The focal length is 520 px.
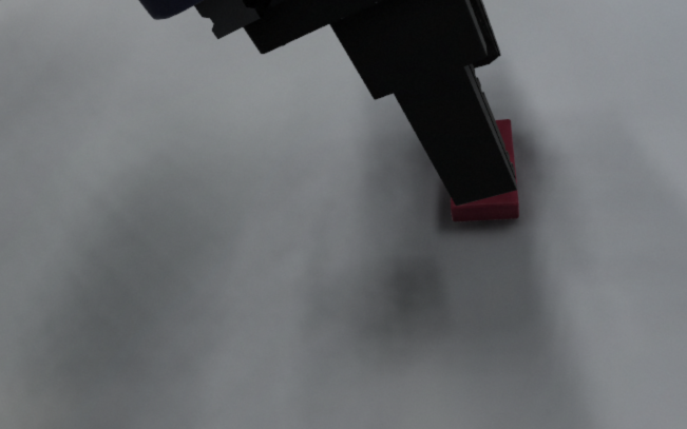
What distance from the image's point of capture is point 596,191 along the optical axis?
0.500ft

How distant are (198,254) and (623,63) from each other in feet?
0.566

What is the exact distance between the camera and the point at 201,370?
142 mm

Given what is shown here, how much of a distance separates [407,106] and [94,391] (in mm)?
115

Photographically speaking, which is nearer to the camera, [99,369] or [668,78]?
[99,369]

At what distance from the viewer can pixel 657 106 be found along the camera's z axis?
0.173m

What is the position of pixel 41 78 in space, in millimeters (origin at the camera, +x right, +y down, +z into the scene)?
(-196, -89, 341)

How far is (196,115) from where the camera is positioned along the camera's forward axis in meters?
0.251

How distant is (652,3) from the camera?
0.222 meters

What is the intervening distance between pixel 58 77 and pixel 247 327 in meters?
0.270

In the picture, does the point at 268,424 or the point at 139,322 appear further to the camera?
the point at 139,322

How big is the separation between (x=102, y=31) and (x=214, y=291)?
1.003 ft

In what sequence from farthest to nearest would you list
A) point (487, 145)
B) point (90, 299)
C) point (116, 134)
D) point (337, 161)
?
point (116, 134)
point (337, 161)
point (90, 299)
point (487, 145)

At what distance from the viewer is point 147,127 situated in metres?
0.254

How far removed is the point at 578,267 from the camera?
13.5cm

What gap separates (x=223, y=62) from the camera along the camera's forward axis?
0.289m

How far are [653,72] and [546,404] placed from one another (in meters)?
0.139

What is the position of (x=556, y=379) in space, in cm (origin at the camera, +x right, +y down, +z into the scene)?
(4.8, 3.7, 11.5)

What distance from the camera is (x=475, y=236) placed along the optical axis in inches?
5.97

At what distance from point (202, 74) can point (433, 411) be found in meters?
0.228

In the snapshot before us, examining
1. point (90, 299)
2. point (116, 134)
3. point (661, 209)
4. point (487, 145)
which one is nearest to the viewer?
point (487, 145)

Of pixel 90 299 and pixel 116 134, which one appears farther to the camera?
pixel 116 134

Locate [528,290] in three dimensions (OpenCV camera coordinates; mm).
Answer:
(48, 20, 134)
